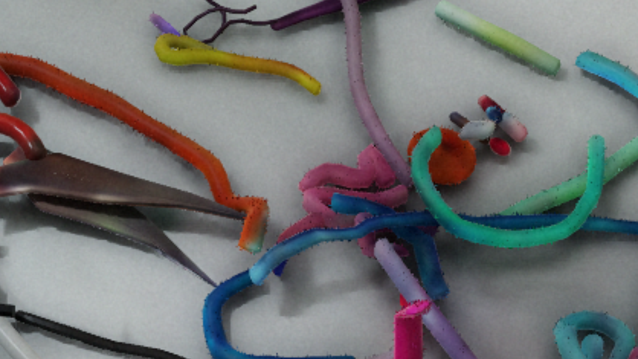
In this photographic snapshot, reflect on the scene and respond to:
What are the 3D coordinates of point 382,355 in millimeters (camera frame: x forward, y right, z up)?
(972, 19, -54)

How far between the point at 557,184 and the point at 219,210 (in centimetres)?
11.0

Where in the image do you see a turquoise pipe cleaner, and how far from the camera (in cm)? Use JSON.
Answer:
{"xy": [423, 156], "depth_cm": 99.8}

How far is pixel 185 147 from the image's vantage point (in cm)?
101.1

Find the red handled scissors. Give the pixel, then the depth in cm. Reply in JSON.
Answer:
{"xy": [20, 170], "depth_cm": 99.7}

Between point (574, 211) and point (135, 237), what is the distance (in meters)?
0.138

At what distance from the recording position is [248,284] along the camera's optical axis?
3.237ft

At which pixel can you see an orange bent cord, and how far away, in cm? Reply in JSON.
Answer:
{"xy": [136, 116], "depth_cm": 101.8}

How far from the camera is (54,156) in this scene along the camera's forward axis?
3.288 feet

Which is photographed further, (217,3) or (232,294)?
(217,3)

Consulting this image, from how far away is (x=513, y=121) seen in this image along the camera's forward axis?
1.023 meters

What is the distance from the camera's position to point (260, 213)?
0.982 meters

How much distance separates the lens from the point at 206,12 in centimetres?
104.4

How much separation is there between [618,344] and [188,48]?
0.175 meters

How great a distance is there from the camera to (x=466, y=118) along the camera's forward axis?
1029 mm

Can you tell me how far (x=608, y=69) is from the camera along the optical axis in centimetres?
103.7

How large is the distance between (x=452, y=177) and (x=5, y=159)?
0.467ft

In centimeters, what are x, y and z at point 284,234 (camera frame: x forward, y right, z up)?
(99.6, -1.1, -1.7)
